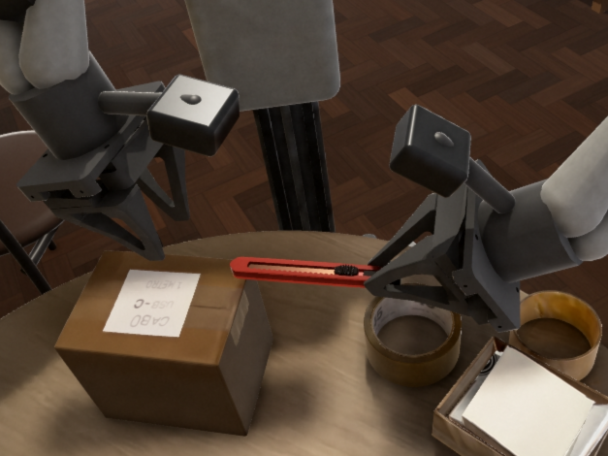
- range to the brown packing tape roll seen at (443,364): 62.3 centimetres
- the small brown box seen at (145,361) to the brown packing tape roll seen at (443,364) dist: 27.1 centimetres
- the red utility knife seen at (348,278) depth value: 48.7 centimetres
